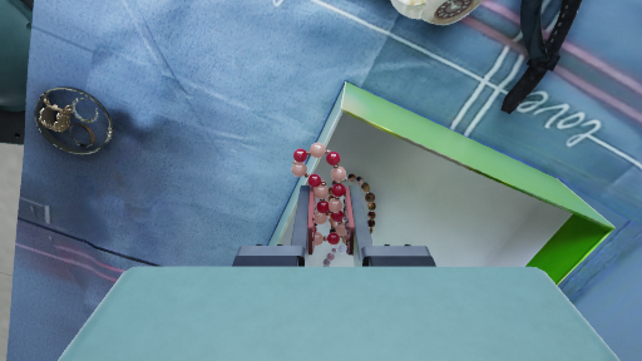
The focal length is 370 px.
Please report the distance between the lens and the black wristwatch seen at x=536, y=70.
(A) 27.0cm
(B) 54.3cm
A

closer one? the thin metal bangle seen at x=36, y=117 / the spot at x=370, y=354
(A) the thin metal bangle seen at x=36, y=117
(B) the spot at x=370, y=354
B

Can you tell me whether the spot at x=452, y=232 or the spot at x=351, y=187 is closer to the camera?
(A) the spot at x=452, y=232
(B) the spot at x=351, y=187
B

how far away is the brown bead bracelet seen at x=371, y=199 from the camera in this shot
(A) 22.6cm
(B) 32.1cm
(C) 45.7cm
B

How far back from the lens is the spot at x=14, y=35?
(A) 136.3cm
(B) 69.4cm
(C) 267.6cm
B

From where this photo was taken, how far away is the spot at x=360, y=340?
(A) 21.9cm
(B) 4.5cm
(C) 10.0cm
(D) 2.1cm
C

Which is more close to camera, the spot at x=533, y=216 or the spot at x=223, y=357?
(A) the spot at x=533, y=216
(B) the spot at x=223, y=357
B

